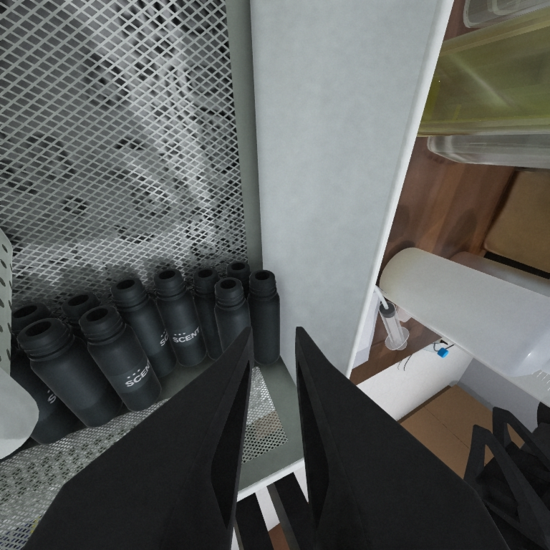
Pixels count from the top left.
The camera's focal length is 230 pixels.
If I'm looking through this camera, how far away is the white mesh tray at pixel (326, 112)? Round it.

Somewhere near 8 cm.

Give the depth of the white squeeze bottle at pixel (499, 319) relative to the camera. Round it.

Its depth is about 19 cm.

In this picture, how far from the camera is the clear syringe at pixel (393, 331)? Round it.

About 33 cm from the camera.

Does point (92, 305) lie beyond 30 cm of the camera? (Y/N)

N

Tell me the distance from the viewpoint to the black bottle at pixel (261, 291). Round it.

About 15 cm.

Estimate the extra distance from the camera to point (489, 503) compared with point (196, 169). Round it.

Depth difference is 9 cm.

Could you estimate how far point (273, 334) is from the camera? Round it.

It's roughly 17 cm from the lens.

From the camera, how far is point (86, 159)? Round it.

Its depth is about 12 cm.

